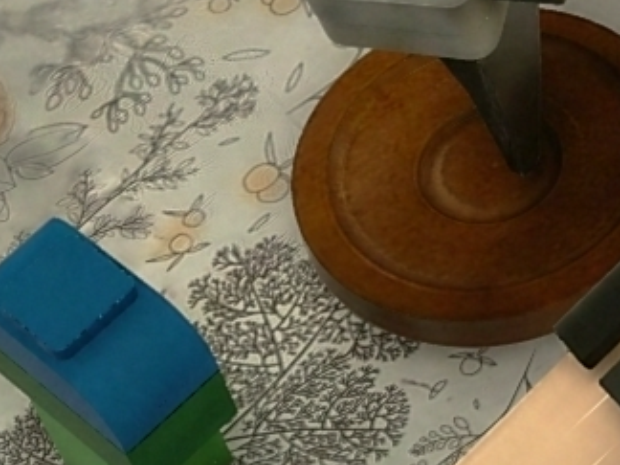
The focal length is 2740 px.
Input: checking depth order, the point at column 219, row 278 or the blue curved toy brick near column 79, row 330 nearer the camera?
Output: The blue curved toy brick near column 79, row 330.
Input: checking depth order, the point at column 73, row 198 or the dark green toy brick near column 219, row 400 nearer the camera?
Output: The dark green toy brick near column 219, row 400.
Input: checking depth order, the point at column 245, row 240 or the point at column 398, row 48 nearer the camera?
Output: The point at column 398, row 48.
